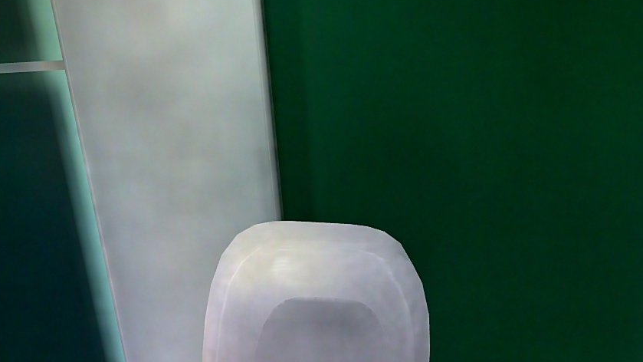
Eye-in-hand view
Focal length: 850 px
depth to the point at column 369, row 111: 0.170 m
the point at column 39, row 58 distance from lens: 0.162 m
distance the point at column 311, row 90 to the point at column 217, row 226: 0.034 m
the point at column 369, row 111–the point at column 50, row 327 distance: 0.086 m
the point at column 217, row 226 observed depth: 0.176 m
Distance (the point at column 39, row 58, the point at column 440, row 168): 0.081 m
